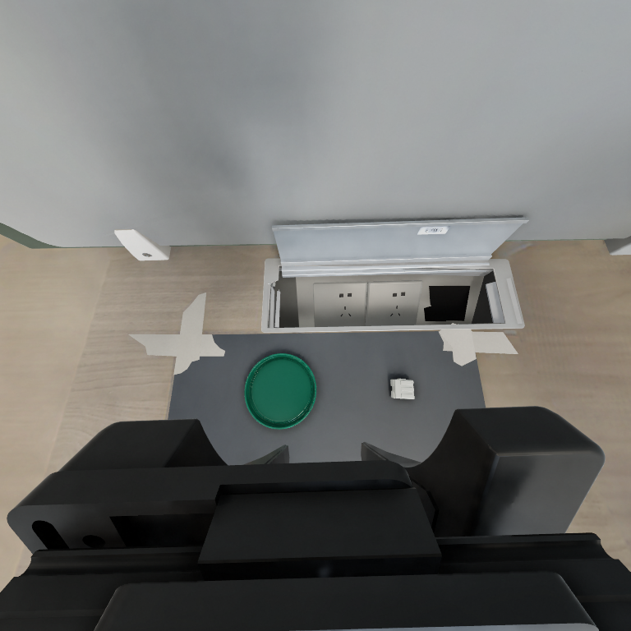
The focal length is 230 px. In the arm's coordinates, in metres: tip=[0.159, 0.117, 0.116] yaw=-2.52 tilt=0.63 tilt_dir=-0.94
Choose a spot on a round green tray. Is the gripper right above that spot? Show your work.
Round green tray: at (283, 375)
Where the gripper would land: (323, 414)
Error right in the picture ~ -0.049 m
Error up in the picture ~ 0.050 m
Picture right, in the arm's axes = (cos(yaw), sin(yaw)) = (cos(-2.52), sin(-2.52)) = (-0.813, -0.582)
Picture up, in the arm's axes = (-sin(yaw), cos(yaw)) = (0.582, -0.813)
Move = error right * picture right + error up * picture up = -0.049 * (-0.813, -0.582) + 0.050 * (0.582, -0.813) = (0.069, -0.012) m
Target = tip + move = (0.159, 0.117) + (0.069, -0.012) = (0.228, 0.105) m
Distance to move = sqrt(0.069**2 + (-0.012)**2) = 0.070 m
Lined up (within 0.02 m)? 0.070 >= 0.02, so no
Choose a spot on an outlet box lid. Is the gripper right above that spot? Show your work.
Outlet box lid: at (486, 237)
Where the gripper would land: (323, 414)
Error right in the picture ~ 0.224 m
Error up in the picture ~ 0.215 m
Picture right, in the arm's axes = (cos(yaw), sin(yaw)) = (cos(-2.52), sin(-2.52)) = (-0.813, -0.582)
Picture up, in the arm's axes = (-sin(yaw), cos(yaw)) = (0.582, -0.813)
Move = error right * picture right + error up * picture up = 0.224 * (-0.813, -0.582) + 0.215 * (0.582, -0.813) = (-0.057, -0.305) m
Target = tip + move = (0.159, 0.117) + (-0.057, -0.305) = (0.102, -0.188) m
Distance to move = sqrt((-0.057)**2 + (-0.305)**2) = 0.310 m
Lined up (within 0.02 m)? 0.310 >= 0.02, so no
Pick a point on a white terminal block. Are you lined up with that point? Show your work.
White terminal block: at (403, 391)
Where the gripper would land: (323, 414)
Error right in the picture ~ 0.100 m
Error up in the picture ~ 0.025 m
Picture right, in the arm's axes = (cos(yaw), sin(yaw)) = (cos(-2.52), sin(-2.52)) = (-0.813, -0.582)
Picture up, in the arm's axes = (-sin(yaw), cos(yaw)) = (0.582, -0.813)
Move = error right * picture right + error up * picture up = 0.100 * (-0.813, -0.582) + 0.025 * (0.582, -0.813) = (-0.067, -0.079) m
Target = tip + move = (0.159, 0.117) + (-0.067, -0.079) = (0.092, 0.038) m
Distance to move = sqrt((-0.067)**2 + (-0.079)**2) = 0.104 m
Lined up (within 0.02 m)? 0.104 >= 0.02, so no
